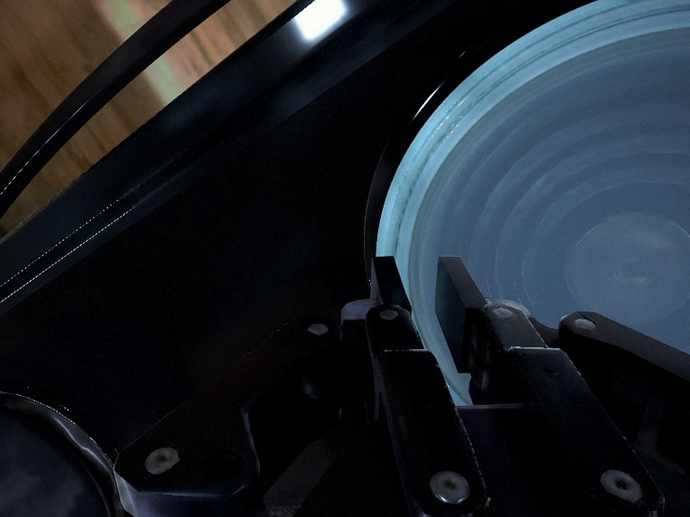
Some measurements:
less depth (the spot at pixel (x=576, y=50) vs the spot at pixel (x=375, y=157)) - The spot at pixel (x=576, y=50).
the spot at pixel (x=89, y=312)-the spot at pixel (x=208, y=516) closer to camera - The spot at pixel (x=208, y=516).
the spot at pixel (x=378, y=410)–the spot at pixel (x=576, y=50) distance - 5.9 in.
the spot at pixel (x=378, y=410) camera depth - 4.1 in.
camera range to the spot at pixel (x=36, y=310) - 13.1 in.
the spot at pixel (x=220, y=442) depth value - 3.4 in.
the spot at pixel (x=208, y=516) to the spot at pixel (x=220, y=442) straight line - 0.5 in.
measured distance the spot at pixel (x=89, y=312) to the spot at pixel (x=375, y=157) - 8.4 in.
